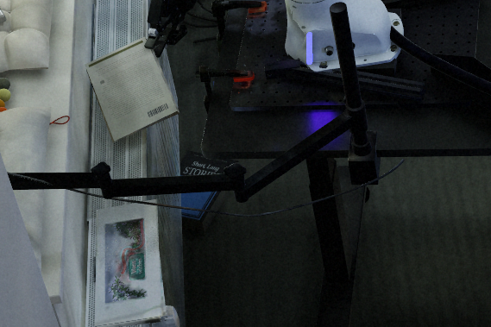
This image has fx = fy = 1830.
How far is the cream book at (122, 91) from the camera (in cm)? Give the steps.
Actual size ≈ 14.4 cm
Endpoints: (98, 102), (163, 75)
Apparent size = √((163 - 98)² + (102 - 75)²) = 70 px
Distance = focal length × actual size / apparent size = 1830 × 14.4 / 70 = 376.5 cm
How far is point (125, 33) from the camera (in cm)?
395.9
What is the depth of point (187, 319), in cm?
406.9
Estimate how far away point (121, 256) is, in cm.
347.8
